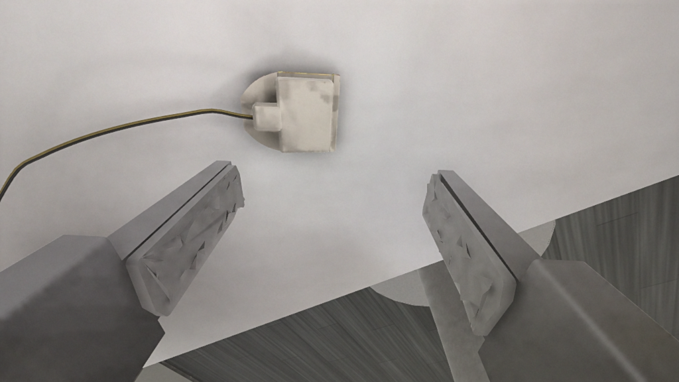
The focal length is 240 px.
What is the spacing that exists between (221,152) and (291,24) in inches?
2.79

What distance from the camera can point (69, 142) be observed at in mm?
91

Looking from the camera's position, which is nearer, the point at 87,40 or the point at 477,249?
the point at 477,249

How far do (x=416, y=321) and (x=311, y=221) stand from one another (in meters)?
1.544

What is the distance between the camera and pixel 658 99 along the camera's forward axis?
0.346 feet

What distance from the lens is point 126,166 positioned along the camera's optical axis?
13.5 cm

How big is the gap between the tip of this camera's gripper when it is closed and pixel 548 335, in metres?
0.056

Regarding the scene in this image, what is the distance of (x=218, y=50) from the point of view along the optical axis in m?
0.104

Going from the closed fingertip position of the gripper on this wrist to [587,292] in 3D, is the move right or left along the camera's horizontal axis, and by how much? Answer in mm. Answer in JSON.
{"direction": "right", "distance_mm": 32}

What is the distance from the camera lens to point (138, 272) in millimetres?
39

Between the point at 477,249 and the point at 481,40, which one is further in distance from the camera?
the point at 481,40

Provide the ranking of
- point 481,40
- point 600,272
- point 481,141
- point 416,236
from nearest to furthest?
point 481,40 → point 481,141 → point 416,236 → point 600,272

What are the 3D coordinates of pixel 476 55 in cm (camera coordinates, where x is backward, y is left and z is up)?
(-10.0, -5.7, 5.7)

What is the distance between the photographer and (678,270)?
112.4 cm

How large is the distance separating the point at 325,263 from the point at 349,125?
97 millimetres

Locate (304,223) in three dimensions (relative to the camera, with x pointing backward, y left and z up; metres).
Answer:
(-0.149, 0.022, -0.020)

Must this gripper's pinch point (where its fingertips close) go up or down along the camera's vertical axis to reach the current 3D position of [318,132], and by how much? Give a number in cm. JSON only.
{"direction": "up", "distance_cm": 2.6}

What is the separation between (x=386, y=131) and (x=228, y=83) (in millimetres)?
77

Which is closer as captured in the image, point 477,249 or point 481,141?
point 477,249

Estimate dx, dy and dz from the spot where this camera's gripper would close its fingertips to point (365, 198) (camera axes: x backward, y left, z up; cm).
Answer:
(-6.3, -1.7, -0.5)

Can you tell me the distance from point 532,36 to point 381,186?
89 mm

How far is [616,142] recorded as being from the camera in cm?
11.6

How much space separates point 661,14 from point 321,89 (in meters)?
0.132

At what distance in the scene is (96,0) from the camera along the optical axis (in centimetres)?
9.7

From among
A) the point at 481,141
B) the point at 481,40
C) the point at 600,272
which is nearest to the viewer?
the point at 481,40

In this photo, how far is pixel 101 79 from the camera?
0.369 ft

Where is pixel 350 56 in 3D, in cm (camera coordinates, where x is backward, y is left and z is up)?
(-10.3, -0.5, 5.8)
